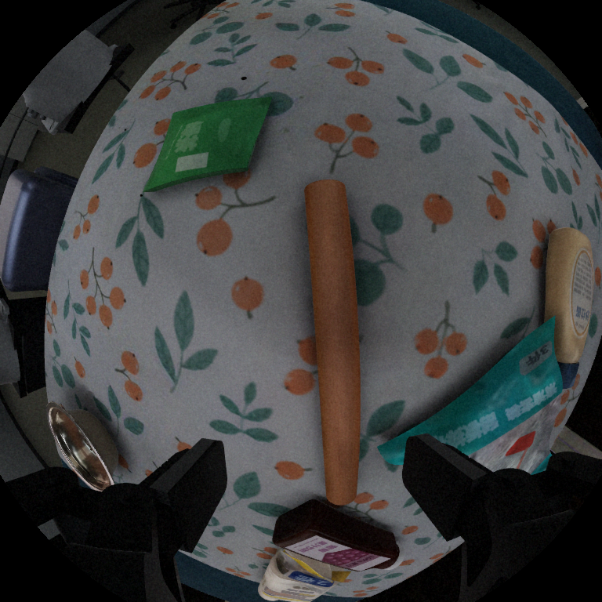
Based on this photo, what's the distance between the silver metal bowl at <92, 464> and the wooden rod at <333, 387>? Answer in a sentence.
Measured in 3D, the distance from the silver metal bowl at <92, 464> to the wooden rod at <333, 387> is 13.8 inches.

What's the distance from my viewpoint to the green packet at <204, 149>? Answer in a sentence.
The camera sees the green packet at <204, 149> at a depth of 5.7 inches.

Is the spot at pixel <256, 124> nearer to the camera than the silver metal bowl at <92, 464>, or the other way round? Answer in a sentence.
In the comparison between the silver metal bowl at <92, 464> and the spot at pixel <256, 124>, the closer to the camera is the spot at pixel <256, 124>.

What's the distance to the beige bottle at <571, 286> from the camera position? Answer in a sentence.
The depth at the beige bottle at <571, 286> is 4.1 inches.

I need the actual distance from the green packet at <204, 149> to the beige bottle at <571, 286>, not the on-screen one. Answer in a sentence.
The straight-line distance between the green packet at <204, 149> and the beige bottle at <571, 286> is 12.4 inches.

